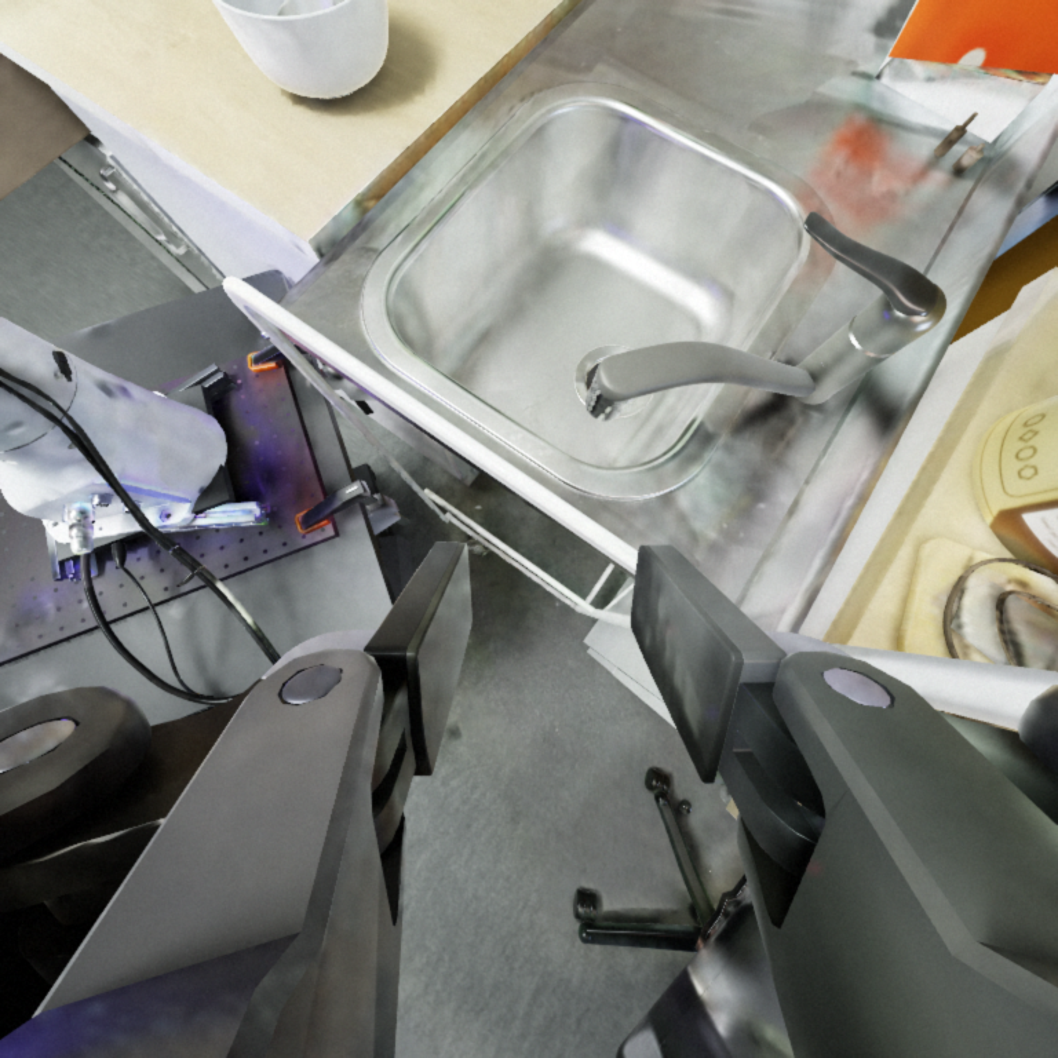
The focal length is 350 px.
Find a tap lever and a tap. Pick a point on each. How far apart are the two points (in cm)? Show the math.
Tap lever: at (907, 285), depth ≈ 23.8 cm
Tap: at (856, 342), depth ≈ 27.7 cm
Offset across the image ≈ 1.8 cm
Depth offset = 27.7 − 23.8 = 3.9 cm
Total distance = √(offset across the image² + depth offset²) = √(1.8² + 3.9²) = 4.3 cm
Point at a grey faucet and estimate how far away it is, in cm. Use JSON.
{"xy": [674, 360], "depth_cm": 18.8}
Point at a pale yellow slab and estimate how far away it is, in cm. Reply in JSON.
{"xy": [937, 579], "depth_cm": 29.3}
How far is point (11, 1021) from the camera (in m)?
0.028
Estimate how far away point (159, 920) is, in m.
0.018
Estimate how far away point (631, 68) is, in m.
0.426
